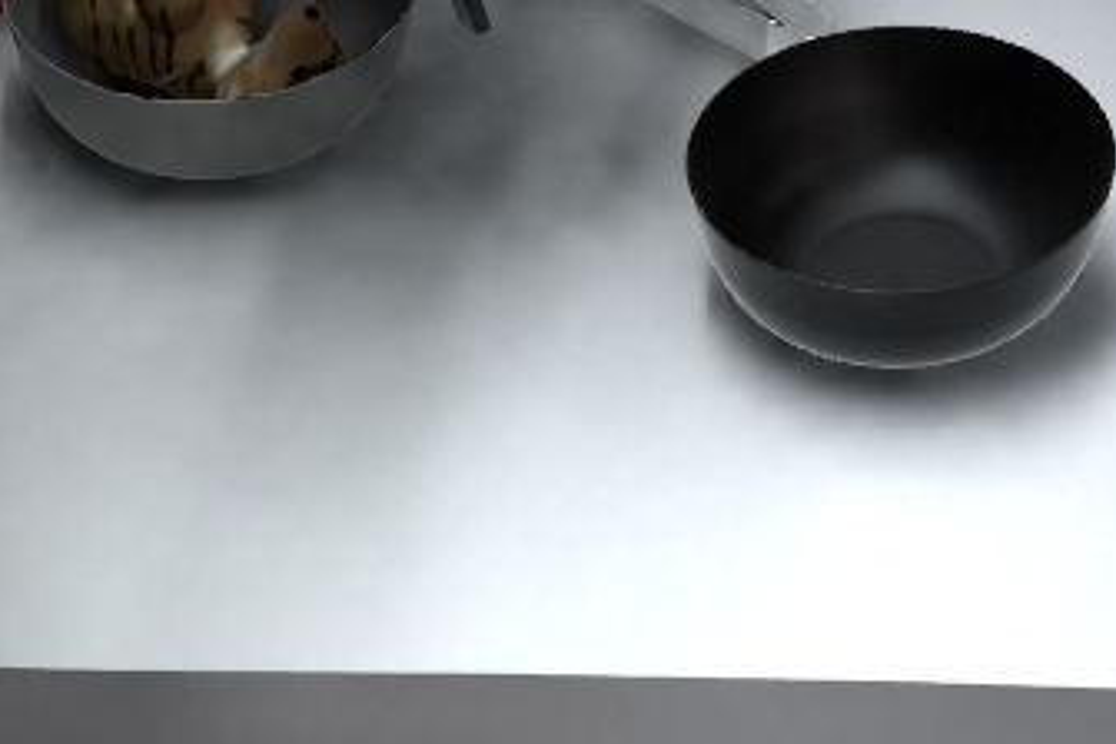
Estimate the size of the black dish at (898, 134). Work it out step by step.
True span: about 16.5 cm
Edges: (691, 197), (1109, 197)
Span in pixels = 1109 - 691 = 418 px
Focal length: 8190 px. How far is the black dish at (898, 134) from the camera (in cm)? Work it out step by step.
Distance = focal length * true span / span in pixels = 8190 * 16.5 / 418 = 323.3 cm
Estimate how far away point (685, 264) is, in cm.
327.6
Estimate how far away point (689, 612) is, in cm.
311.7
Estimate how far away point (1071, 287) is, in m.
3.259
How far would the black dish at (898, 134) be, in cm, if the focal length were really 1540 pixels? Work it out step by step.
Distance = focal length * true span / span in pixels = 1540 * 16.5 / 418 = 60.8 cm
